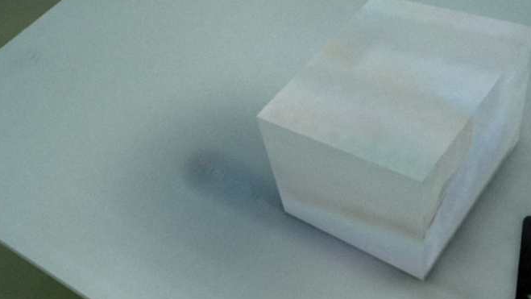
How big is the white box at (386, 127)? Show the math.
Physical size ≈ 32.4 cm
Edge pixels: (319, 228), (464, 12)
Apparent size = √((464 - 319)² + (228 - 12)²) = 260 px
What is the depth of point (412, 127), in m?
0.609
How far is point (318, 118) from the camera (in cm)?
65.0
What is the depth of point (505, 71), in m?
0.634
